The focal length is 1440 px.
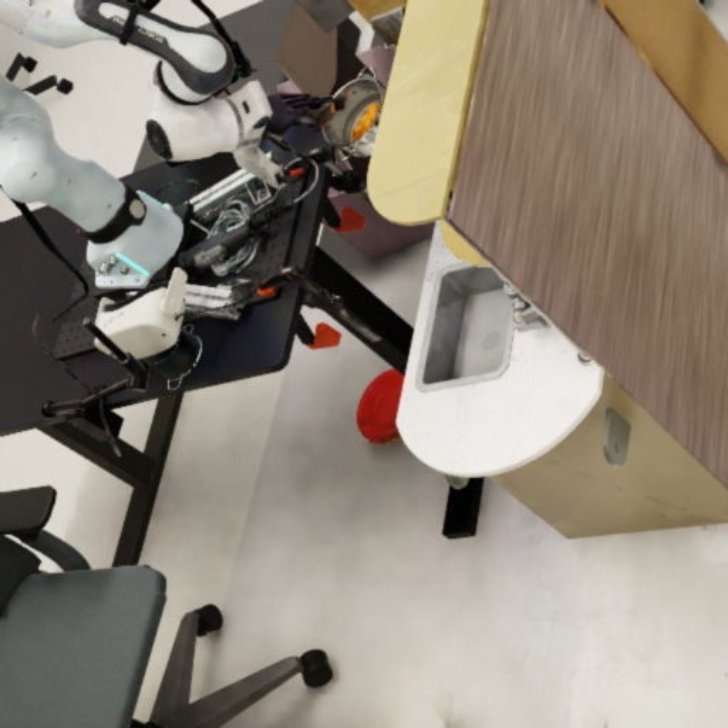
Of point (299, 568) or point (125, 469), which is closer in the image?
point (299, 568)

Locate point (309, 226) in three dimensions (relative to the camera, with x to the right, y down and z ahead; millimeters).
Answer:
(-98, -246, 2571)

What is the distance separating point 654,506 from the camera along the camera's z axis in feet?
8.435

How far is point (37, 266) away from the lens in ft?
10.225

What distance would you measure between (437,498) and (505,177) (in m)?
1.145

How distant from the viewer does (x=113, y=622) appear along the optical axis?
271.9 centimetres

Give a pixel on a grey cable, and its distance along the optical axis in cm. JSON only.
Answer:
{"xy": [223, 226], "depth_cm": 269.8}

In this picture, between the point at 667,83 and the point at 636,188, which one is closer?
the point at 636,188

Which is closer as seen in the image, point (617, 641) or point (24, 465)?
point (617, 641)

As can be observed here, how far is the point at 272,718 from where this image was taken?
3019 mm

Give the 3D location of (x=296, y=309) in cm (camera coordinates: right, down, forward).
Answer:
(-11.7, -9.5, 248.6)

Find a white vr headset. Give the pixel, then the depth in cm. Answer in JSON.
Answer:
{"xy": [152, 309], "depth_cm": 247.8}

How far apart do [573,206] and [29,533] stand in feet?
4.362

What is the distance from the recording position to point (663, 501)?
8.345 feet

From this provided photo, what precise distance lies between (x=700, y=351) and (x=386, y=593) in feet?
2.984

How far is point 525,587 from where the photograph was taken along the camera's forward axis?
9.120 ft

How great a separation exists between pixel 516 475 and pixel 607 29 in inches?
31.02

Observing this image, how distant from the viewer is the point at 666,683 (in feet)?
8.172

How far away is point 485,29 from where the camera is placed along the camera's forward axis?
2.071 meters
